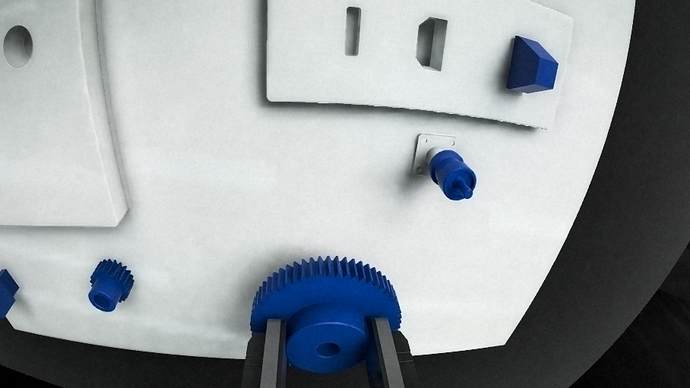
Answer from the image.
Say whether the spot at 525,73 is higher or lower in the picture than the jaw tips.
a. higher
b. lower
a.
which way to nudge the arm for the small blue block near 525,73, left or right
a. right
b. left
a.
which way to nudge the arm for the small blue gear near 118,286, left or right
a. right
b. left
b.
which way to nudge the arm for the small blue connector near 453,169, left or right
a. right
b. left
a.
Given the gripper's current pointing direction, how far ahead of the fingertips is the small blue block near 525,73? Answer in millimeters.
22 mm
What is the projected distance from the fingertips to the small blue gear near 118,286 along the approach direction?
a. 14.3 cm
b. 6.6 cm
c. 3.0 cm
c.
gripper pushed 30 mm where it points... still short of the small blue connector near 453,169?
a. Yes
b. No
b.
